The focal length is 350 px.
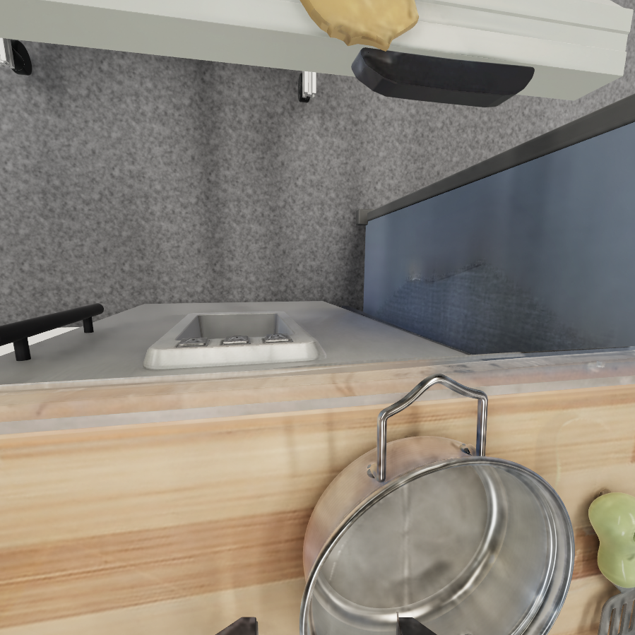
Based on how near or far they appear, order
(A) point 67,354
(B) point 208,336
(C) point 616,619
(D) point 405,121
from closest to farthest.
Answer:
(C) point 616,619 → (A) point 67,354 → (B) point 208,336 → (D) point 405,121

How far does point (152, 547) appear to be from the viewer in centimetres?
11.8

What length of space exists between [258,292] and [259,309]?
6.13 inches

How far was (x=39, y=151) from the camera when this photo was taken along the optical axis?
60.5 centimetres

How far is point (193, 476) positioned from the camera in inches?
4.64

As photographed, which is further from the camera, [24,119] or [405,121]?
[405,121]

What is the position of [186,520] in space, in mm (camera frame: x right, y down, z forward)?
(-46, 72, 119)

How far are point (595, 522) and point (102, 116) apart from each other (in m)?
0.79

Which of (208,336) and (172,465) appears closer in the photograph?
(172,465)

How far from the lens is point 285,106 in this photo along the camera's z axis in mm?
677

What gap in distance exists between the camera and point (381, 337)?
325 mm

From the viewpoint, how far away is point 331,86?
69.0 cm

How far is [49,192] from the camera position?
0.61m

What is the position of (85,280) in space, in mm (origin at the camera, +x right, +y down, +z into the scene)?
(-416, -63, 641)

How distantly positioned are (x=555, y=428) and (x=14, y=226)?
2.596 ft

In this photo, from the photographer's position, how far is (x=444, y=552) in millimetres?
143

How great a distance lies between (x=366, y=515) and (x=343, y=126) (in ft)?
2.36
